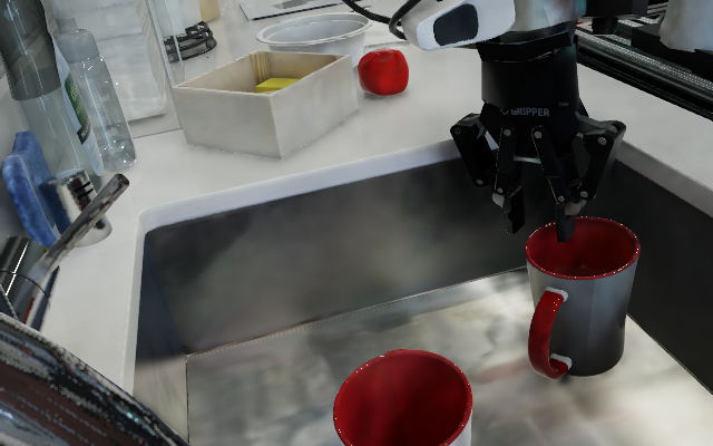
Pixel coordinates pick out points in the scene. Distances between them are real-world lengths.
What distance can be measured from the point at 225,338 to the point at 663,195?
420mm

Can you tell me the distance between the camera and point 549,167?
0.50 metres

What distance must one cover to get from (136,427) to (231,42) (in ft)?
3.53

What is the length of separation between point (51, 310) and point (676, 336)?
1.602 feet

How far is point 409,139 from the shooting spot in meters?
0.61

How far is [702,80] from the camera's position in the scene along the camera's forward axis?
0.66 m

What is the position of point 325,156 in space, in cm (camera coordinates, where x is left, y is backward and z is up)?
(2.9, -60.6, 6.2)

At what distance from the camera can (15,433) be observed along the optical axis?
5.7cm

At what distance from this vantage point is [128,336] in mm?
408

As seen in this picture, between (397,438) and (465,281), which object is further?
(465,281)

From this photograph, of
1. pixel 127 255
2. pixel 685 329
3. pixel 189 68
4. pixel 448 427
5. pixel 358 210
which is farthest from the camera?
pixel 189 68

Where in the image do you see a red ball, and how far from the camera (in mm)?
(381, 77), 716 mm

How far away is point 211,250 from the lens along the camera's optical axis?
1.954 feet

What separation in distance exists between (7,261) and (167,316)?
0.871ft

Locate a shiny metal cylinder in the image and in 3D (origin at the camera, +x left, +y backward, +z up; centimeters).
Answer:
(25, 261), at (17.3, -33.8, -2.0)

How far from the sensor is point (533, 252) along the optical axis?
55.2 centimetres

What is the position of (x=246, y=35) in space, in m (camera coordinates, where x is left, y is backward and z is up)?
(0.189, -1.114, 0.323)

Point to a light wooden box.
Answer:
(320, 105)

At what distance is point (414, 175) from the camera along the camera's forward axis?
61.3 centimetres

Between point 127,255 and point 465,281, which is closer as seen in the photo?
point 127,255

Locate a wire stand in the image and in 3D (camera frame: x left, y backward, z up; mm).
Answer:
[195, 35], at (253, -1019, 296)
